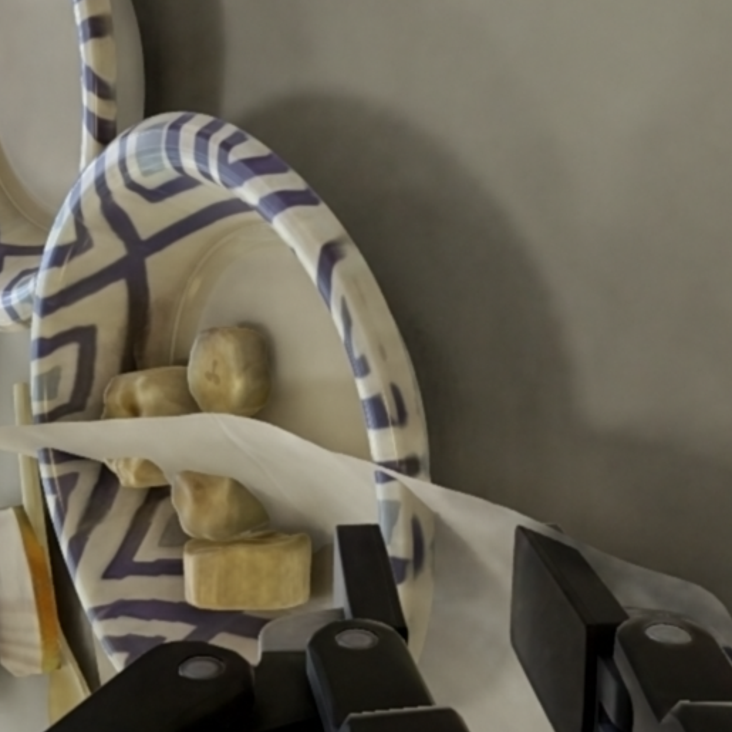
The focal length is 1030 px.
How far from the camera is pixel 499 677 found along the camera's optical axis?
8.75 inches

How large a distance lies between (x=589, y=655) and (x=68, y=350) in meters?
0.189

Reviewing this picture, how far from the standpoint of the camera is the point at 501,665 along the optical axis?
0.220 metres

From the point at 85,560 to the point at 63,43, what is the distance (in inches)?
6.23

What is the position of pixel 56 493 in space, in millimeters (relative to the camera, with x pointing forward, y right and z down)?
(285, -88, 36)

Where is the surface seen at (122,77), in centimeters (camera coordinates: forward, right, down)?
(27.2, -6.6, -7.8)

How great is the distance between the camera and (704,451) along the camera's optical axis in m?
0.186

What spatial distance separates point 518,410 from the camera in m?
0.213

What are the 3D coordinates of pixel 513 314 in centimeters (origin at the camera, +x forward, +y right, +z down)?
(21.1, 3.0, -1.0)

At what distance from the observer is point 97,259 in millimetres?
267

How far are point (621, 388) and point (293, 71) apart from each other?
112 mm

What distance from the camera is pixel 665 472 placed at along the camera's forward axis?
19.2 cm

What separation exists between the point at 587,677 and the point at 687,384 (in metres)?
0.069

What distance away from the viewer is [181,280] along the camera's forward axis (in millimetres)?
278

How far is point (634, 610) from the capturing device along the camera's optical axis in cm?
14.5

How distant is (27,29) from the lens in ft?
1.058
